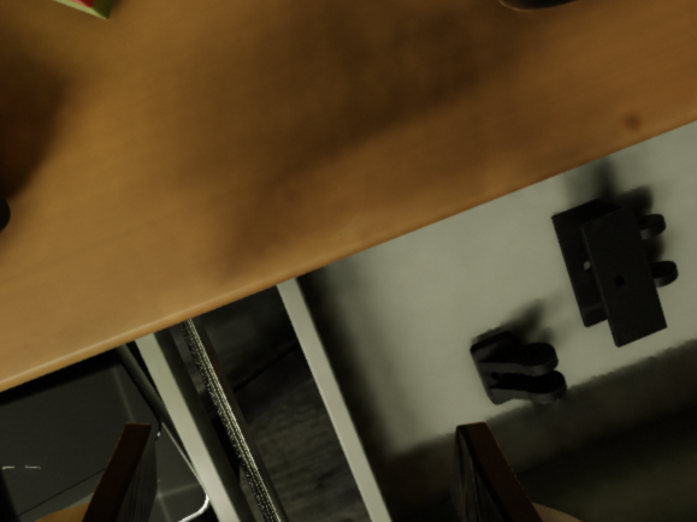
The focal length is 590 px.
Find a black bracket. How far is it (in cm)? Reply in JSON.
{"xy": [614, 248], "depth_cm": 32.4}
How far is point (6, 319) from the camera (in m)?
0.185
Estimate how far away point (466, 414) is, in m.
0.376
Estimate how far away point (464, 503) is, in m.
0.137
